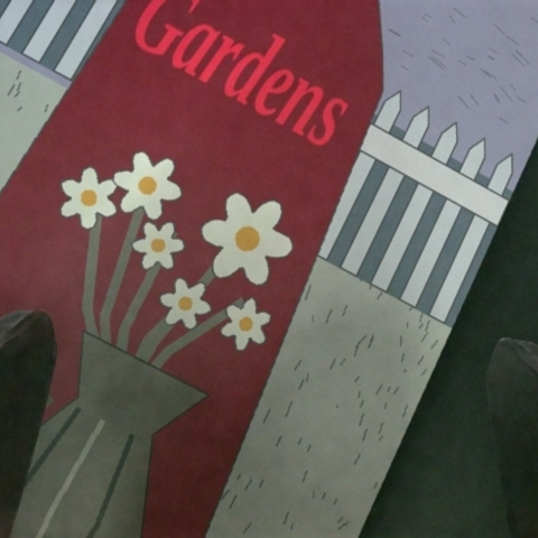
Please check if the fingers are aligned to the surface at (479, 240) within 3 centimetres. Return JSON.

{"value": false}

How far is the fingertip position from the surface at (123, 226) in cm? Return JSON.

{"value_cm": 4.5}

How much more must the gripper move forward for its fingers to be level with the surface at (479, 240) in cm? Return JSON.

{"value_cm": 3.9}

